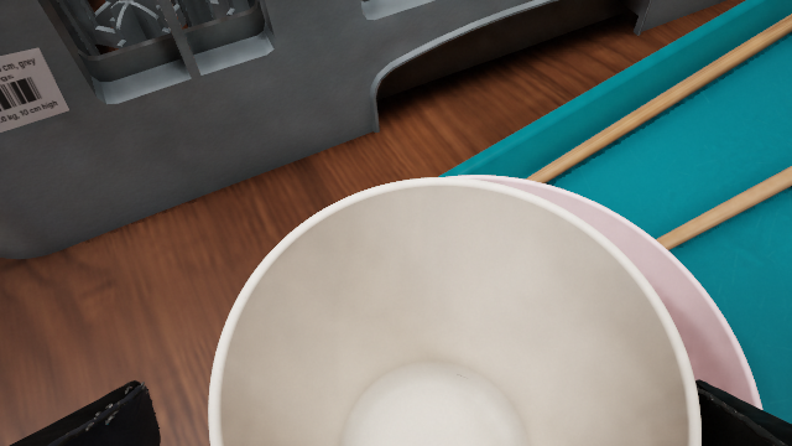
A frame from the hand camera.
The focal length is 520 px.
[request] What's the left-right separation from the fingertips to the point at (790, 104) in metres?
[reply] right by 0.175
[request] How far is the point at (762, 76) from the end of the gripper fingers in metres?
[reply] 0.253
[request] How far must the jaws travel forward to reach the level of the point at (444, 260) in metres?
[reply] 0.036
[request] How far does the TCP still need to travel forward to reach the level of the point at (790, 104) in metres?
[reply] 0.167
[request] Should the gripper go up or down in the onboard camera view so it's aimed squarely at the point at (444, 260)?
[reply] up
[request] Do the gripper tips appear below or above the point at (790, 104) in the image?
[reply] below
